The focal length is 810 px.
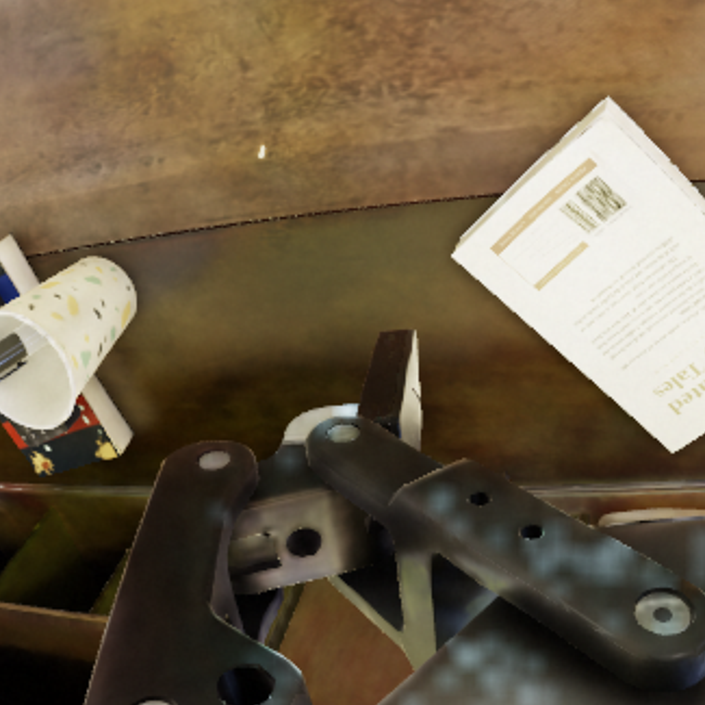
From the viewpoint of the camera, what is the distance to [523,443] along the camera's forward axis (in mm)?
553

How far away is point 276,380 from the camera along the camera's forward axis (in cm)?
58.4

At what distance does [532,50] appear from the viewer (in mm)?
427

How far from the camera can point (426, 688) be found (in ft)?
0.246

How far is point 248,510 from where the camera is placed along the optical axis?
112mm

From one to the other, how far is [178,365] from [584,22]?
37.3 centimetres

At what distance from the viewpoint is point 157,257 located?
55.8 centimetres

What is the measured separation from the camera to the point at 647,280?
0.441m

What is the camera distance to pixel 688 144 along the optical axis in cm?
41.9

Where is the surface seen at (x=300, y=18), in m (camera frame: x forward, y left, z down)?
(0.460, 0.036, -0.200)

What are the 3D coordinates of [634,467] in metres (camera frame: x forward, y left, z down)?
(0.537, -0.196, 0.081)
